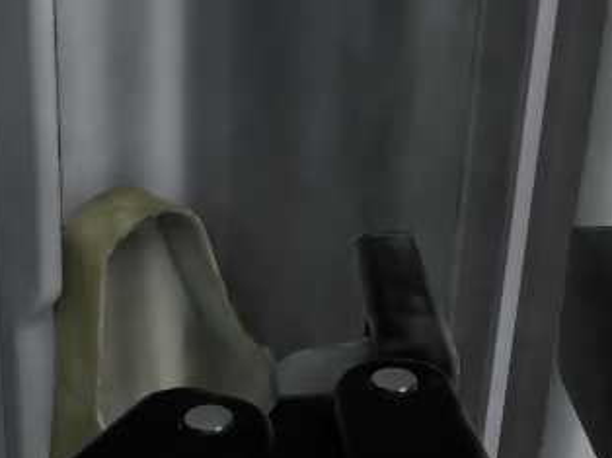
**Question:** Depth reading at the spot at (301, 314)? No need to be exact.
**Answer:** Approx. 0.34 m.

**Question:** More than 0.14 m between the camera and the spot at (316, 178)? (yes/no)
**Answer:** Yes.

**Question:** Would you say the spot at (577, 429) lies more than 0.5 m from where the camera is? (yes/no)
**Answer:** No.

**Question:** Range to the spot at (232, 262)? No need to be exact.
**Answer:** Approx. 0.31 m.

